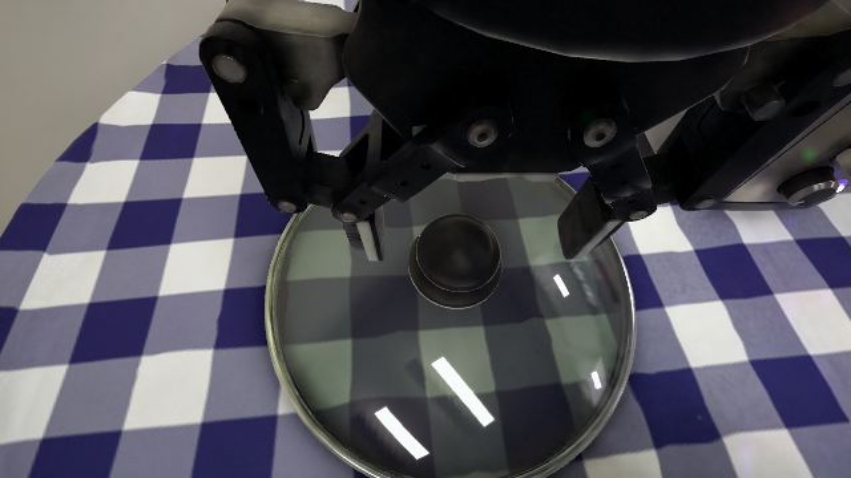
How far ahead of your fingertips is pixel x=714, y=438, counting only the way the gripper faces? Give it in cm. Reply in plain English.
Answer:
The gripper's remaining advance to be level with pixel x=714, y=438 is 7.3 centimeters.
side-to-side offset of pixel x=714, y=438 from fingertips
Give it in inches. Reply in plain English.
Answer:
The side offset from the fingertips to pixel x=714, y=438 works out to 6.0 inches to the right.
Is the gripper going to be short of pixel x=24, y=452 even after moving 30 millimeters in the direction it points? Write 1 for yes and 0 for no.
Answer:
1
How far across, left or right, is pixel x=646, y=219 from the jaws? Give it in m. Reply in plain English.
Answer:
The lateral offset of pixel x=646, y=219 from the gripper fingertips is 0.156 meters to the right.
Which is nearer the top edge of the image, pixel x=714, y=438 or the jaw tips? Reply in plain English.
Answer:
The jaw tips are nearer the top of the image than pixel x=714, y=438.
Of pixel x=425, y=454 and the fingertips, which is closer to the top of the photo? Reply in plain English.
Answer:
The fingertips are closer to the top edge than pixel x=425, y=454.
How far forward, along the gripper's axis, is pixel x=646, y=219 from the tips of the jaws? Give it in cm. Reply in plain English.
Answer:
The fingertips would draw even with pixel x=646, y=219 after a forward move of 6.7 centimeters.
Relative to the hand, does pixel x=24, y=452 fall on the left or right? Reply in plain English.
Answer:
With respect to the fingers, pixel x=24, y=452 is located on the left.
